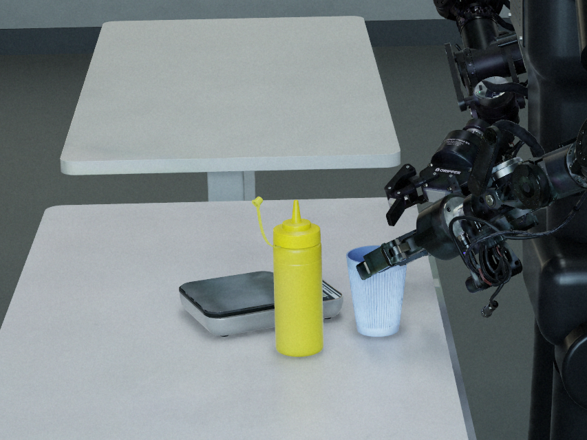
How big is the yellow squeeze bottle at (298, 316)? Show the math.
Physical size: about 14.5 cm
Endpoints: (297, 249), (300, 356)
Size in pixels = sqrt((300 - 297)^2 + (356 - 249)^2) = 107 px
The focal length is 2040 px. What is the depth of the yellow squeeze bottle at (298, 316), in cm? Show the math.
Distance = focal length * physical size / size in pixels = 2040 * 14.5 / 107 = 276.4 cm
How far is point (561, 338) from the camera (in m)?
2.688
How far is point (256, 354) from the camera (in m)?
2.655
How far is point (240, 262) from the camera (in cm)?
301.7
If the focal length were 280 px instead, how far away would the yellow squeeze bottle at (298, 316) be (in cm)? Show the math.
Distance = focal length * physical size / size in pixels = 280 * 14.5 / 107 = 37.9 cm
